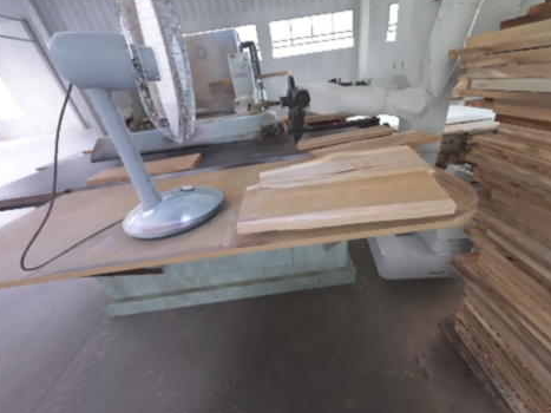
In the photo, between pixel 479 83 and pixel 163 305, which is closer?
pixel 479 83

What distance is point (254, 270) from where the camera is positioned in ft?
4.61

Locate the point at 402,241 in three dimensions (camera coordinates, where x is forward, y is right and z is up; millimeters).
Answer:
(1313, 808, -224)

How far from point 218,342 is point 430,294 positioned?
4.126ft

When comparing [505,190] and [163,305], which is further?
[163,305]

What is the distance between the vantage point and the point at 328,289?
4.601 feet

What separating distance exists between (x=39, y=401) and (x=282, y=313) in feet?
4.12

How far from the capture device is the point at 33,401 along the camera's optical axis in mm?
1166

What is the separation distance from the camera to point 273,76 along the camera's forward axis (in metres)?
1.40

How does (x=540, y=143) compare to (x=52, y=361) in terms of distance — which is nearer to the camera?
(x=540, y=143)

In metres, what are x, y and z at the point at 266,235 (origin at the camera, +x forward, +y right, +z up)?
(0.521, -0.014, -0.071)

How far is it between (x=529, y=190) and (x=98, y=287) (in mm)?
2503

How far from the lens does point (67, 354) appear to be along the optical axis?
1.37 meters

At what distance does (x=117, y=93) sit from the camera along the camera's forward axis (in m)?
1.20

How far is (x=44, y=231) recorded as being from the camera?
743mm

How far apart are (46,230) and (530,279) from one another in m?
1.41

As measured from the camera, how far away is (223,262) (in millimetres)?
1354
